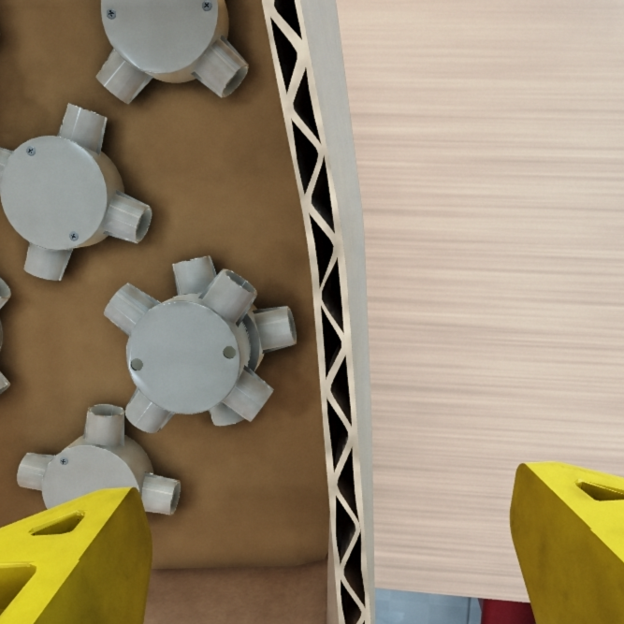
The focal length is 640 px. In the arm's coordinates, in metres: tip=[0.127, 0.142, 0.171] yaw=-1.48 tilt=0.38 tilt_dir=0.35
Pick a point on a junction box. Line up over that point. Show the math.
Junction box: at (190, 359)
Going straight down, the gripper lands at: (350, 347)
Gap right in the picture ≈ -0.090 m
Gap up in the picture ≈ -0.032 m
Picture right, in the arm's axes = (cos(yaw), sin(yaw)) = (cos(-1.48), sin(-1.48)) = (0.091, -0.996)
Picture up, in the arm's axes = (-sin(yaw), cos(yaw)) = (0.996, 0.091)
Move = gap right · picture right + gap up · picture up = -0.090 · (0.091, -0.996) + (-0.032) · (0.996, 0.091) = (-0.040, 0.087) m
Target = tip + move = (0.127, 0.142) + (-0.040, 0.087) = (0.087, 0.229) m
Length of the move = √((-0.040)² + 0.087²) = 0.096 m
Already lined up (within 0.02 m)? 0.096 ≥ 0.02, so no
